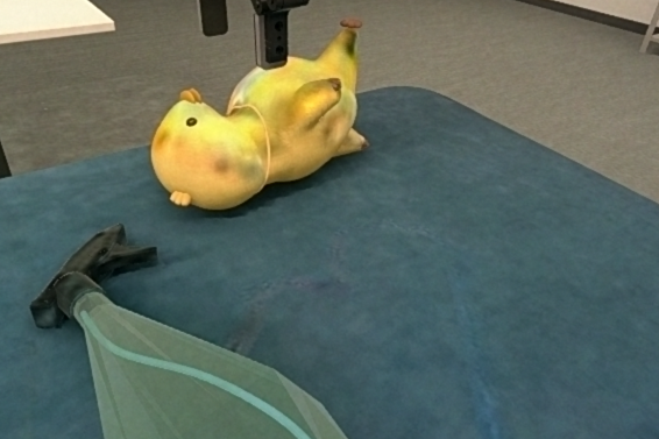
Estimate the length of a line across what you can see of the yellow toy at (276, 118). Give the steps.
Real span ≈ 19.1 cm
Edges: (156, 173), (354, 84)
Apparent span = √((354 − 156)² + (173 − 84)²) = 217 px
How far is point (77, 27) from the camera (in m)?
1.095
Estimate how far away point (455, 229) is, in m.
0.437
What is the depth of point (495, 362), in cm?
32.2
